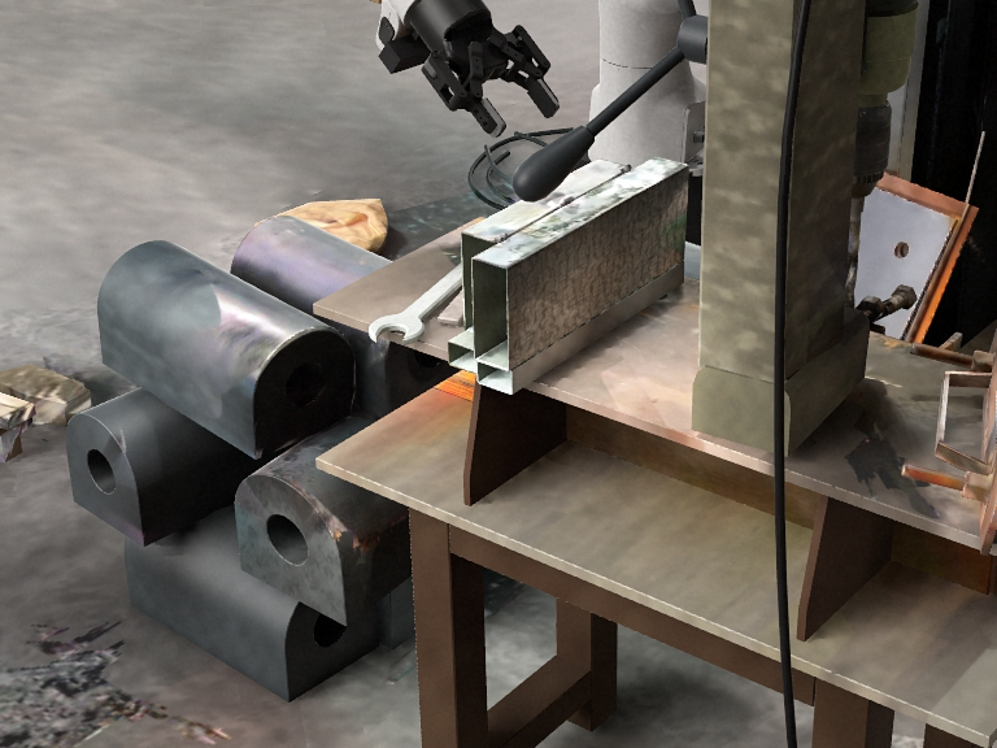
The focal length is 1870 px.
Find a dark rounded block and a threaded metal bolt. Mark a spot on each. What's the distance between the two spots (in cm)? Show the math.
Dark rounded block: pixel (212, 335), depth ≈ 207.6 cm
Threaded metal bolt: pixel (908, 298), depth ≈ 193.8 cm
Difference across the image ≈ 74.4 cm
Depth difference = 207.6 - 193.8 = 13.8 cm
Straight-line distance = sqrt(difference across the image^2 + depth difference^2) = sqrt(74.4^2 + 13.8^2) = 75.7 cm
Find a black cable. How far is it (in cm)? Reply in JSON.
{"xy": [804, 4], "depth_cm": 127.2}
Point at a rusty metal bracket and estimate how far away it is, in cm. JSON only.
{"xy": [979, 377], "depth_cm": 150.2}
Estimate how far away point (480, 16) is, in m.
1.943
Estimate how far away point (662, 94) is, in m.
2.312
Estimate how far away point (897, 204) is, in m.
2.621
